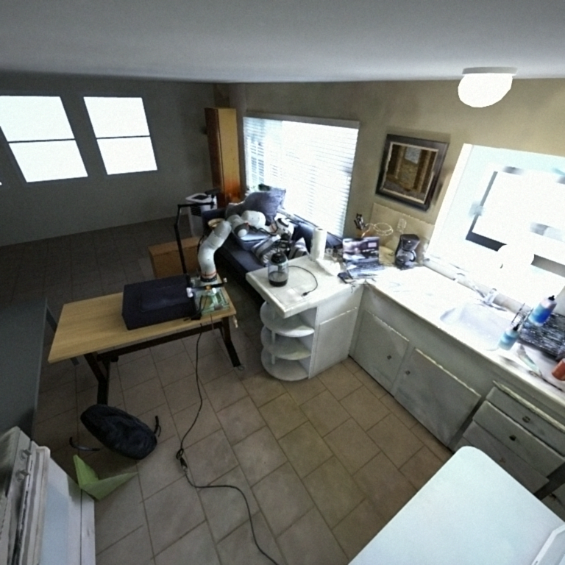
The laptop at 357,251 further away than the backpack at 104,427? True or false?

True.

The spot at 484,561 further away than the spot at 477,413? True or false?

False.

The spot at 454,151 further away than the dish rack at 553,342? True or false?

True.

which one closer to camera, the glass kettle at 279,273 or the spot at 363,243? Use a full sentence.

Looking at the glass kettle at 279,273 and the spot at 363,243, what sits nearer the lens is the glass kettle at 279,273.

